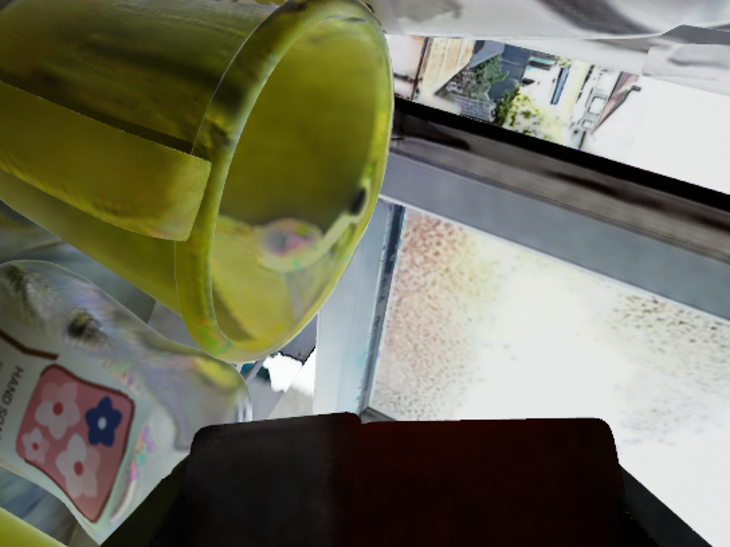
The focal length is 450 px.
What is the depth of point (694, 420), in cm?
39.7
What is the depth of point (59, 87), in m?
0.146
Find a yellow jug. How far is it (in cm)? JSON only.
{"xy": [265, 122], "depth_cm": 25.1}
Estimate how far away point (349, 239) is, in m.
0.254
